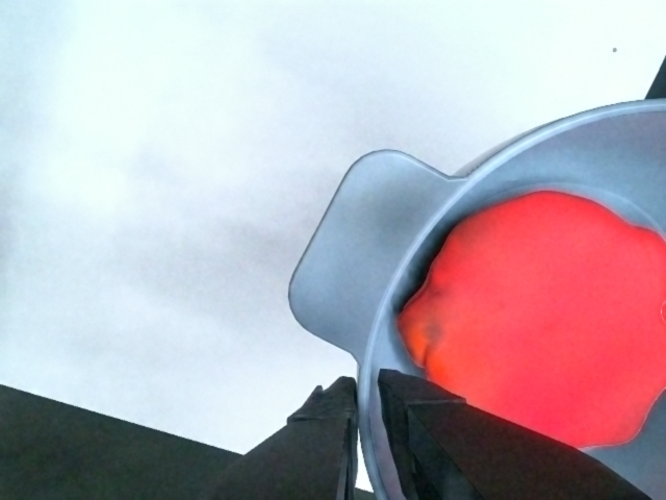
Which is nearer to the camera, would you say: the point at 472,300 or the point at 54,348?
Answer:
The point at 472,300.
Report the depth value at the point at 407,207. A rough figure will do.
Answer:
About 11 centimetres.
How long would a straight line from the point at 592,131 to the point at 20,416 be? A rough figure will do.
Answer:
About 28 centimetres.
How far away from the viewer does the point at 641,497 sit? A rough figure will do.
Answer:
About 7 centimetres.
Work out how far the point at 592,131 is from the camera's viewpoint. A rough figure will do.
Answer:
About 14 centimetres.
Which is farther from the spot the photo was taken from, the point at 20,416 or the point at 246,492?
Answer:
The point at 20,416.
